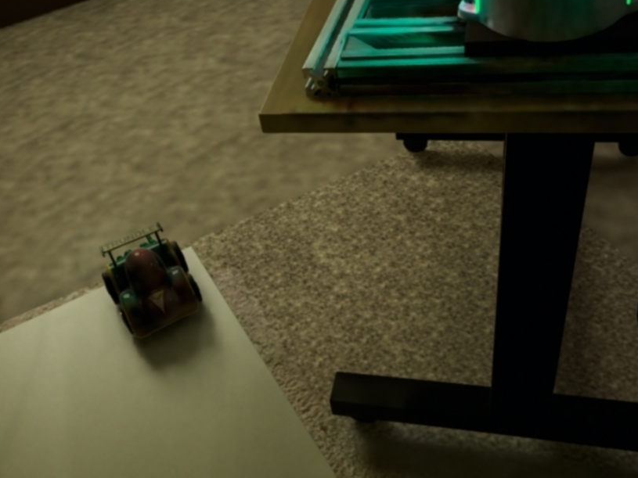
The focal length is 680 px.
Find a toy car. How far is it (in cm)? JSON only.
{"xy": [149, 270], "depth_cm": 51.0}
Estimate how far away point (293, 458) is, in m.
0.427
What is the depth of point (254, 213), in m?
1.785
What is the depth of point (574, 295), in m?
1.413
